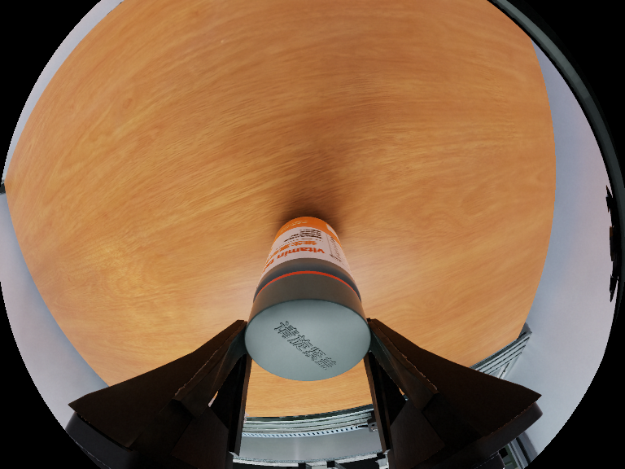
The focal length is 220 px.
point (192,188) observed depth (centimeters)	16
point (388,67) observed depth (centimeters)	13
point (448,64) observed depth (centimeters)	13
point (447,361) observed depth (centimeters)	4
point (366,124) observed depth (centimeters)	15
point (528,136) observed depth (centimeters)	15
